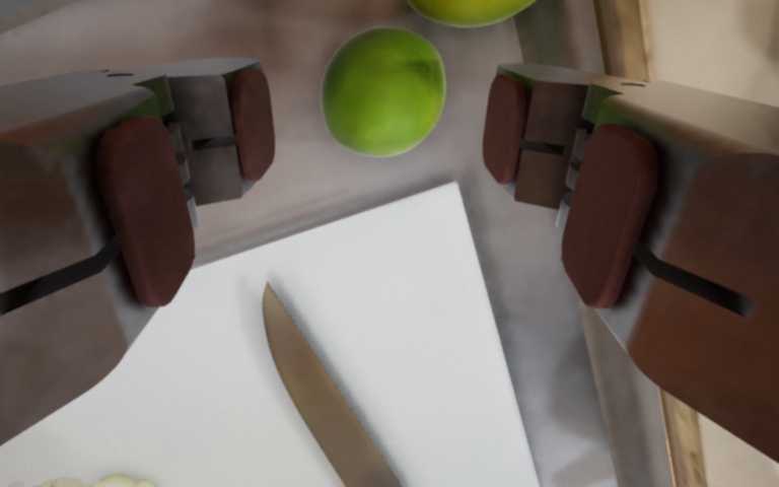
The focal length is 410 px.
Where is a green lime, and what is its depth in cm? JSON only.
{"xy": [404, 102], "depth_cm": 15.2}
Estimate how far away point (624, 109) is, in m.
0.069
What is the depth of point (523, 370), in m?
0.254
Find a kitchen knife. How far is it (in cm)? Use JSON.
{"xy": [321, 415], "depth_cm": 24.3}
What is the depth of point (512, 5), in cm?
14.7
